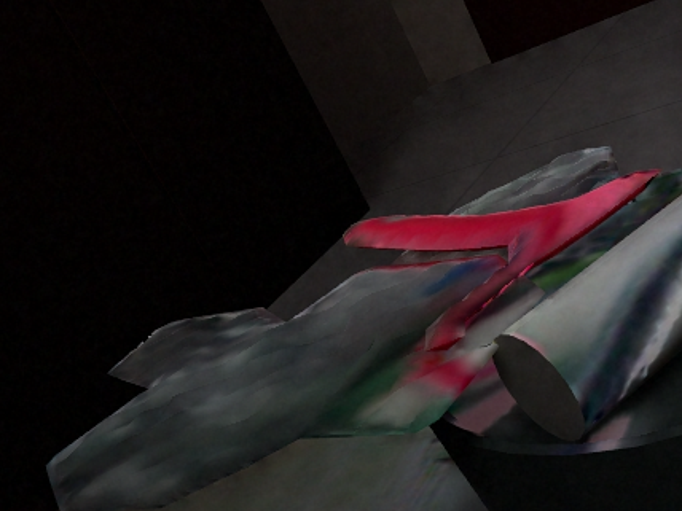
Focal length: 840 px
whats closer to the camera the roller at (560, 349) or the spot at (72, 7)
roller at (560, 349)

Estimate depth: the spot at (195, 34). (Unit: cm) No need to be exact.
166

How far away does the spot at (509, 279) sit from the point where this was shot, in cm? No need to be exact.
30

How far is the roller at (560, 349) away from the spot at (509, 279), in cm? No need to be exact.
6

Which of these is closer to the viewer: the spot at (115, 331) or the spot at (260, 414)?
spot at (260, 414)

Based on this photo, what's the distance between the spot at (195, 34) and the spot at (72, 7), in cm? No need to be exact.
26

